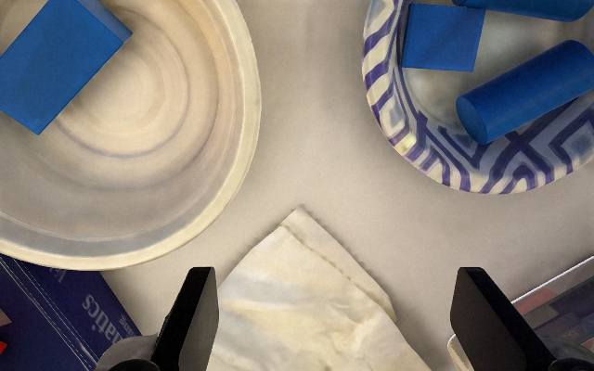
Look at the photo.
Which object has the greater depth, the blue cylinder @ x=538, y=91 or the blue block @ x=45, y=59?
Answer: blue cylinder
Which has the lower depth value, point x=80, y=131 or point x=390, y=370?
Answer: point x=80, y=131
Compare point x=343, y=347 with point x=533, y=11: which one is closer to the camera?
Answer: point x=533, y=11
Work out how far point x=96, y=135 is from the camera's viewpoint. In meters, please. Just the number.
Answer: 0.208
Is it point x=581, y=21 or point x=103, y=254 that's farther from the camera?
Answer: point x=581, y=21
